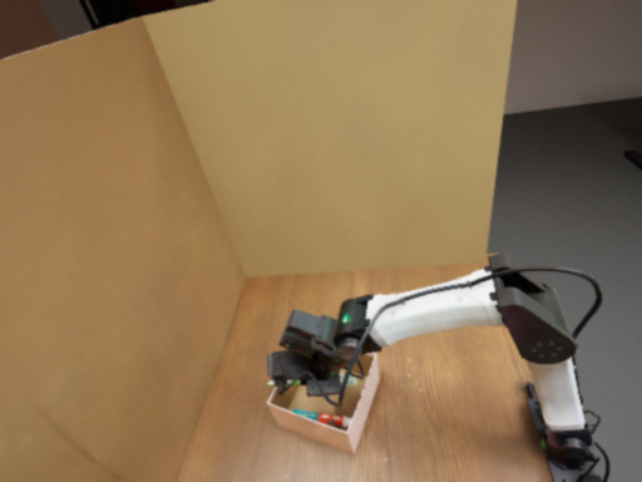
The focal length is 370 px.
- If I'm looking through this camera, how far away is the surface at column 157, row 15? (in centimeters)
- 79.8 centimeters.
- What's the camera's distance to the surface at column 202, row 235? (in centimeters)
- 98.2 centimeters.
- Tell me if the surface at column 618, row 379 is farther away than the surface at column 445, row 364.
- Yes.
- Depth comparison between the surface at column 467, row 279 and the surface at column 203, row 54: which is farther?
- The surface at column 203, row 54.
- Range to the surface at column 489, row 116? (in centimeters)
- 85.7 centimeters.
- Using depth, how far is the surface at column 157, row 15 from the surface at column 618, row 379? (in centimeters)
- 201.6 centimeters.
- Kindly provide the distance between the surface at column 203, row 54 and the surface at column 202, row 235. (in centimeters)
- 43.7 centimeters.
